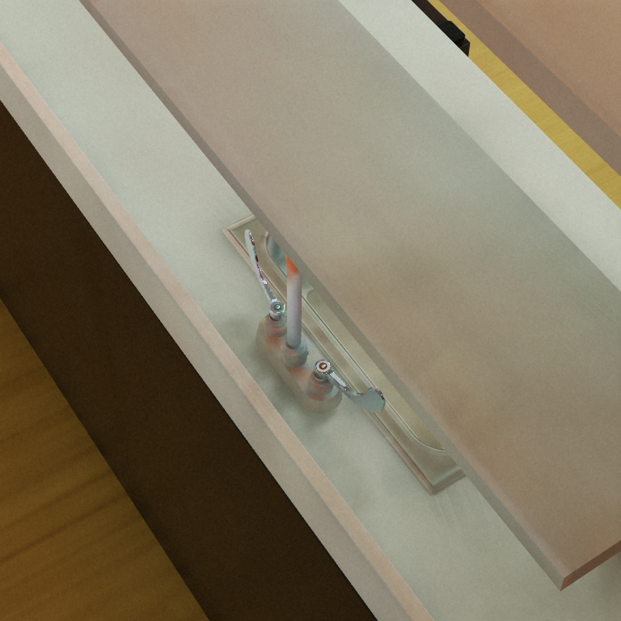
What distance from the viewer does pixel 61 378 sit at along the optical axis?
2700 millimetres

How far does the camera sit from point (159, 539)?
257.6 centimetres

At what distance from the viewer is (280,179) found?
1.304 meters

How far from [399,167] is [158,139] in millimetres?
768

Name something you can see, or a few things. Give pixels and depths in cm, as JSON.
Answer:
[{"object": "faucet spout", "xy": [296, 314], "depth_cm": 167.5}, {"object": "faucet handle", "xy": [275, 314], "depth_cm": 175.1}]

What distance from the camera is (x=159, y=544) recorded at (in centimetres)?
259.6

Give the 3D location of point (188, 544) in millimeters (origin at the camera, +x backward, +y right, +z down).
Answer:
(-2352, -202, 389)

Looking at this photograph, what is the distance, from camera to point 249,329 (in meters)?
1.817

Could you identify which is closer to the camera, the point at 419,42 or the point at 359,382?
the point at 359,382

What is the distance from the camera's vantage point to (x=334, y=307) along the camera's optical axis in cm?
124.0

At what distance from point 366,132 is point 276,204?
0.118 metres

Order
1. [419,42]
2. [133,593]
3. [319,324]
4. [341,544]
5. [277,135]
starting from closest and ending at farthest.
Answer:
[277,135], [341,544], [319,324], [419,42], [133,593]

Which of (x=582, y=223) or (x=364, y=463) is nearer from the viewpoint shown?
(x=364, y=463)

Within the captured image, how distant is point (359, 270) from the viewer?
4.078ft

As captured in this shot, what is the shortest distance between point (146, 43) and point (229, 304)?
50.5 centimetres

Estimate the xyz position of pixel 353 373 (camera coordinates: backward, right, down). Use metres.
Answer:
(-1.778, 0.054, 0.079)

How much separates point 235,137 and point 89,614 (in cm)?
141.0

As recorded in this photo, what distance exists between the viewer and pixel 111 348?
7.104 ft
